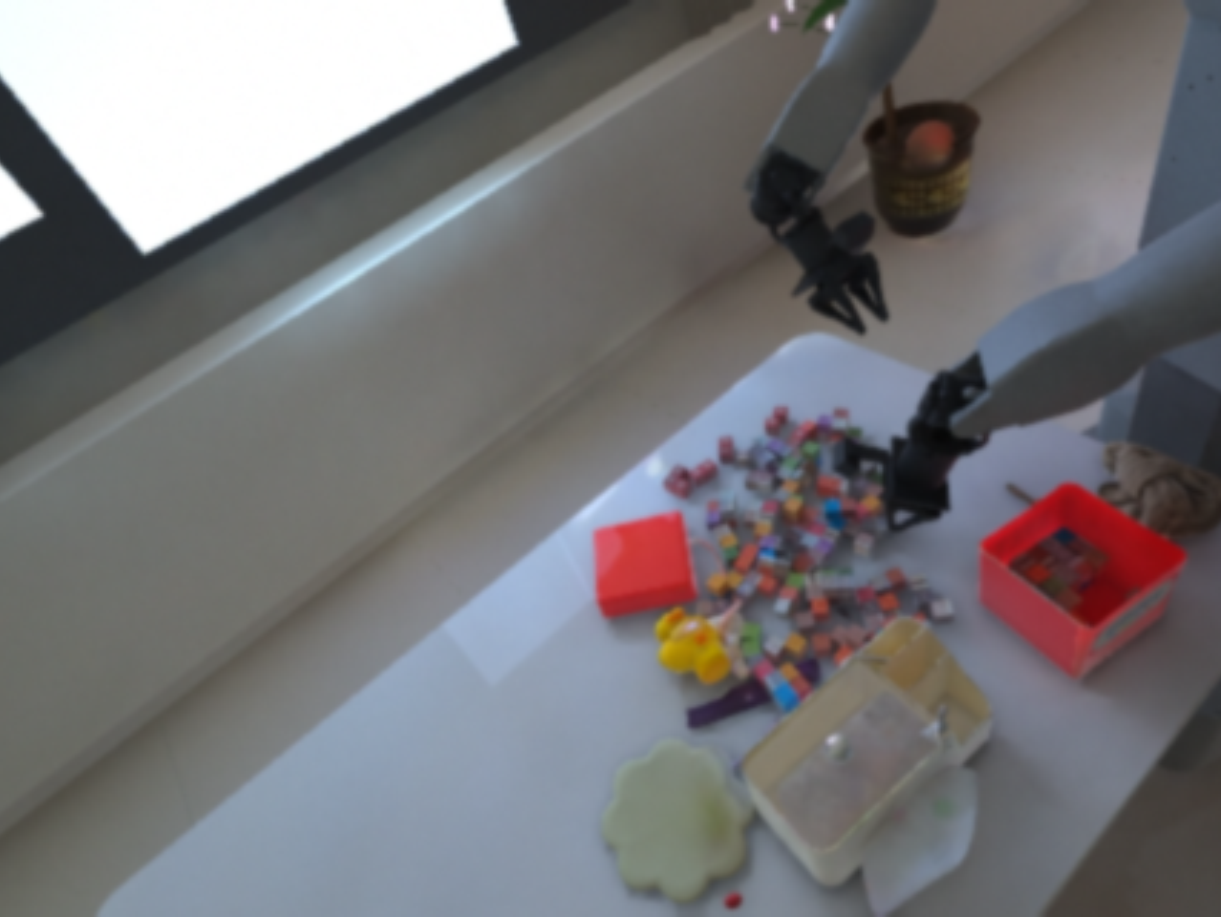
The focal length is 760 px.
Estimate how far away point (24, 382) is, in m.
1.547
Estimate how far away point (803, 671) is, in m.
0.908
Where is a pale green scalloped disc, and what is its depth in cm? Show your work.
Location: (680, 823)
Edges: (609, 805), (744, 835)
Size in pixels = sqrt((744 - 609)**2 + (835 - 805)**2) = 138 px
Actual size ~ 15.3 cm
Distance = focal length * actual size / size in pixels = 760 * 15.3 / 138 = 84.3 cm
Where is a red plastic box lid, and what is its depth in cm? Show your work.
Location: (660, 543)
Edges: (596, 573), (690, 554)
Size in pixels = sqrt((690 - 596)**2 + (573 - 554)**2) = 96 px
Actual size ~ 13.2 cm
Distance = focal length * actual size / size in pixels = 760 * 13.2 / 96 = 104.5 cm
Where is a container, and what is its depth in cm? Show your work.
Location: (835, 772)
Edges: (782, 814), (908, 701)
Size in pixels = sqrt((908 - 782)**2 + (814 - 701)**2) = 169 px
Actual size ~ 16.7 cm
Distance = focal length * actual size / size in pixels = 760 * 16.7 / 169 = 75.1 cm
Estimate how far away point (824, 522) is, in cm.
102.9
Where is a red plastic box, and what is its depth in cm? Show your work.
Location: (1147, 560)
Edges: (1023, 636), (1123, 514)
Size in pixels = sqrt((1123 - 1023)**2 + (636 - 514)**2) = 158 px
Actual size ~ 16.9 cm
Distance = focal length * actual size / size in pixels = 760 * 16.9 / 158 = 81.3 cm
